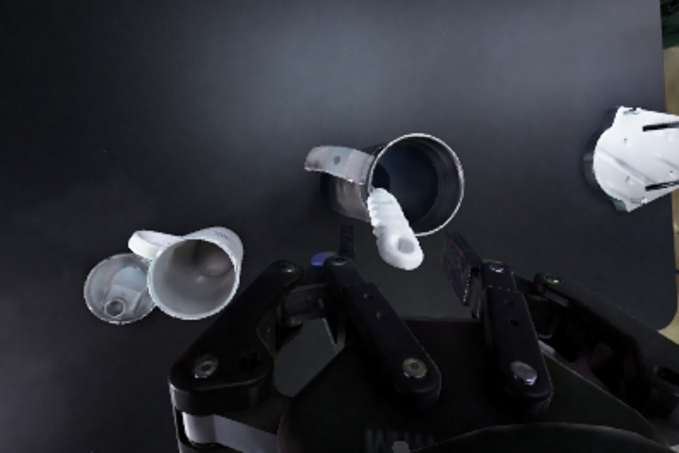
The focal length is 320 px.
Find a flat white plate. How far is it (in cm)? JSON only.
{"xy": [626, 164], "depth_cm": 57.6}
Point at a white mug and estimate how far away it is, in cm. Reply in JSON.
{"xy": [199, 270], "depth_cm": 43.0}
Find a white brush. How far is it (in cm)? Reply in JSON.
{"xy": [383, 211], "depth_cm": 19.4}
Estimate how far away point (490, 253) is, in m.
0.543
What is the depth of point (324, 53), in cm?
46.6
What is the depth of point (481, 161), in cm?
53.2
